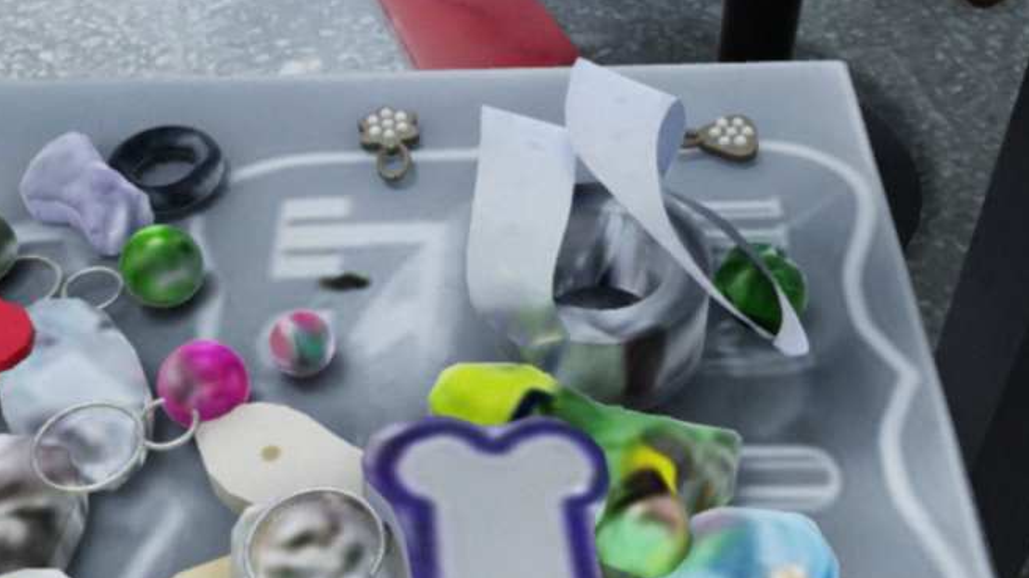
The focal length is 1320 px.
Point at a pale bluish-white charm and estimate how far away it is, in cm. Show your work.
Location: (84, 382)
Opposite edges: (11, 431), (139, 361)
Size in the image = sqrt((139 - 11)^2 + (431 - 361)^2) = 146 px
Actual size ≈ 2.4 cm
Depth = focal length * actual size / size in the image = 1320 * 2.4 / 146 = 21.7 cm
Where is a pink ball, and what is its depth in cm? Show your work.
Location: (195, 393)
Opposite edges: (165, 359), (205, 421)
Size in the image = sqrt((205 - 165)^2 + (421 - 359)^2) = 74 px
Actual size ≈ 1.3 cm
Depth = focal length * actual size / size in the image = 1320 * 1.3 / 74 = 23.2 cm
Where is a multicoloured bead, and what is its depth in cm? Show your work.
Location: (303, 343)
Opposite edges: (268, 343), (334, 343)
Size in the image = 334 - 268 = 66 px
Actual size ≈ 1.2 cm
Depth = focal length * actual size / size in the image = 1320 * 1.2 / 66 = 24.0 cm
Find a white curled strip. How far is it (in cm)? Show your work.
Location: (538, 204)
Opposite edges: (539, 120), (675, 393)
Size in the image = sqrt((675 - 539)^2 + (393 - 120)^2) = 305 px
Actual size ≈ 5.4 cm
Depth = focal length * actual size / size in the image = 1320 * 5.4 / 305 = 23.4 cm
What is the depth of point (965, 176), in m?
0.848
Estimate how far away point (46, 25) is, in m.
0.955
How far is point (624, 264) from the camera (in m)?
0.254
